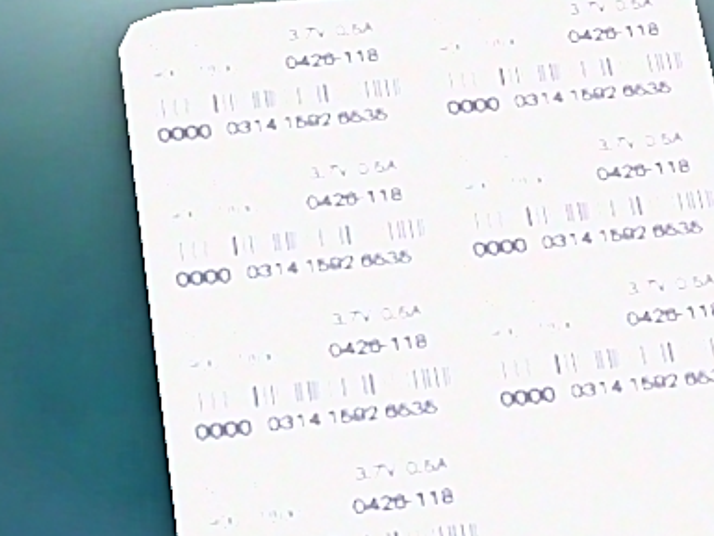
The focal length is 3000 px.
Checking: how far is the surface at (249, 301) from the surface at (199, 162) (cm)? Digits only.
2.7
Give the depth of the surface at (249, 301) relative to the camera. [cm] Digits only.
46.8
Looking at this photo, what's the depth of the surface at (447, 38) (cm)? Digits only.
49.4
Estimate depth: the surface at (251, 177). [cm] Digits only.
47.9
